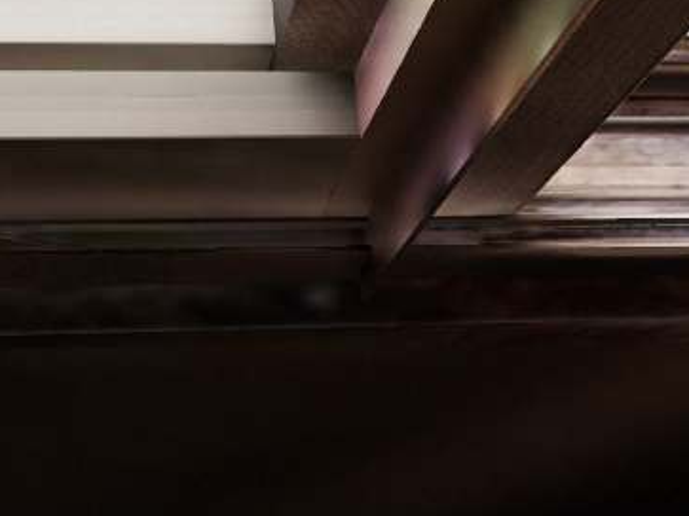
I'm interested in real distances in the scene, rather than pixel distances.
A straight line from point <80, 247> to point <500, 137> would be 11.6 centimeters long.
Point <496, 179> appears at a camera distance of 33.7 centimeters.
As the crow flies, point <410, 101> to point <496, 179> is 5.9 centimeters.
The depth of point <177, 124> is 29.6 centimeters.
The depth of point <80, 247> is 34.0 centimeters.
